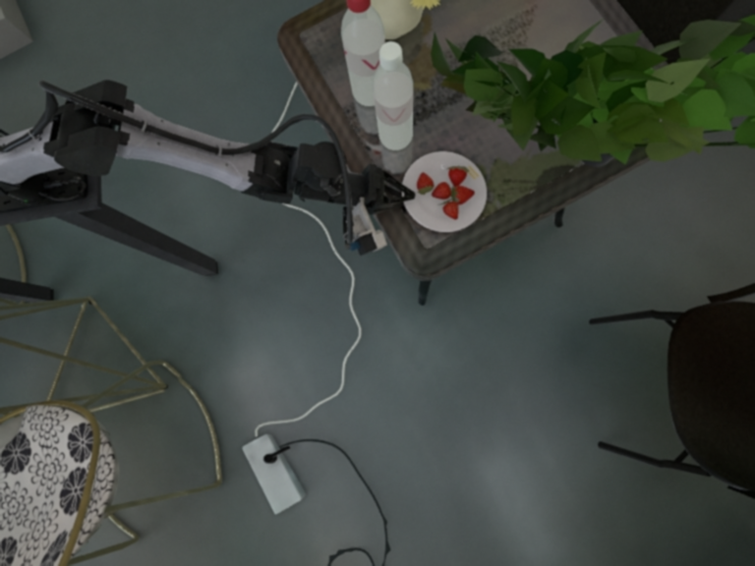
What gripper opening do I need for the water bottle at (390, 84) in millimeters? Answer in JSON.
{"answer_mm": 62}

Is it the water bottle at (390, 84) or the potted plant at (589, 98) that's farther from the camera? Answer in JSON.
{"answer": "water bottle"}

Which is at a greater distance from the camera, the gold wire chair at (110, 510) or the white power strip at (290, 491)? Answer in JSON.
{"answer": "white power strip"}

